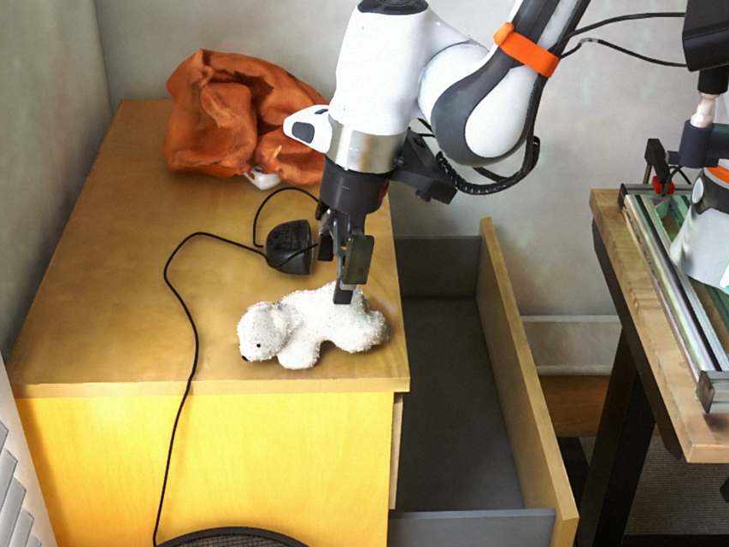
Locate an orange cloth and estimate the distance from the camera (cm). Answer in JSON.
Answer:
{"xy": [243, 102], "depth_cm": 141.1}

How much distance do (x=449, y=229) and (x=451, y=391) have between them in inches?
16.64

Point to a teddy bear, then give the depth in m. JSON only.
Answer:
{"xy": [260, 325], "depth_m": 1.039}

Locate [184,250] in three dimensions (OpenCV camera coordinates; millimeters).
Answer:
(-261, -33, 1280)

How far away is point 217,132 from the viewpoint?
55.56 inches

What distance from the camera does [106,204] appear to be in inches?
54.34

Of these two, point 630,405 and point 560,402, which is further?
point 560,402

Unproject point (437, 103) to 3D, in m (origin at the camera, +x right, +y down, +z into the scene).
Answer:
(0.072, -0.166, 0.863)

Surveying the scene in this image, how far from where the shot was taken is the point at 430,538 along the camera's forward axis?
50.94 inches

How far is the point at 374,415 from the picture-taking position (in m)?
1.102

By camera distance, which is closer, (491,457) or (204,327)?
(204,327)

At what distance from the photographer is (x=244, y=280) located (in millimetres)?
1222

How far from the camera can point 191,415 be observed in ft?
3.574

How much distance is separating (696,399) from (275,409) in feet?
1.727

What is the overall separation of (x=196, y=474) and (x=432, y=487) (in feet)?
1.655

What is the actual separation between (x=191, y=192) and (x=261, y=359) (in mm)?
451

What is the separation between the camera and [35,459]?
1122mm

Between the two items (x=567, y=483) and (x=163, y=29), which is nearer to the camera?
(x=567, y=483)

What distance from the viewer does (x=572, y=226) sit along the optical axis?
6.498ft
